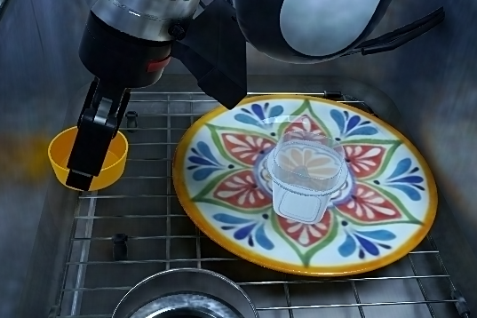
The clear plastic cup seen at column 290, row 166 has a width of 2.8 inches.
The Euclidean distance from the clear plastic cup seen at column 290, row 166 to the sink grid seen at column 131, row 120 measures 8.2 inches.
